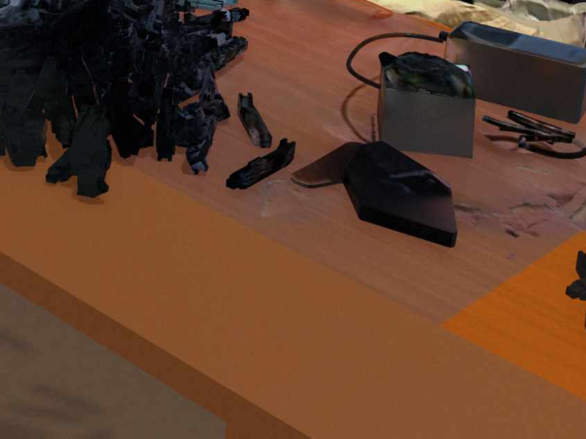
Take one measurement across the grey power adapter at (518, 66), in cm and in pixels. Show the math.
True size ~ 6.9 cm
Edges: (510, 107), (526, 34)
Size in pixels = sqrt((526 - 510)**2 + (107 - 34)**2) = 75 px
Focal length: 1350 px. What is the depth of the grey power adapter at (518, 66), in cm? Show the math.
Depth = focal length * true size / size in pixels = 1350 * 6.9 / 75 = 124.2 cm
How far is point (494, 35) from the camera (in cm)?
121.5
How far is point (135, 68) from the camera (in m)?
1.122
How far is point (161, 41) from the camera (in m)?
1.147
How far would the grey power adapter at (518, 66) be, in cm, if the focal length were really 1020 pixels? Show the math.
Depth = focal length * true size / size in pixels = 1020 * 6.9 / 75 = 93.8 cm
